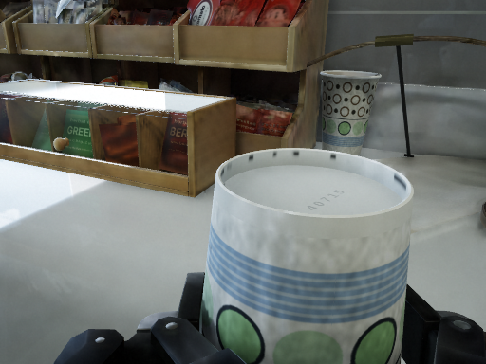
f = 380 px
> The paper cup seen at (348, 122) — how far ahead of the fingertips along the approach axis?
39.9 centimetres
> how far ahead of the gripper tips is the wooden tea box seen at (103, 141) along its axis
30.4 centimetres
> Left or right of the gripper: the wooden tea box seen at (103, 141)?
left
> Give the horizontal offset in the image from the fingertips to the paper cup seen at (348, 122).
15.8 centimetres right
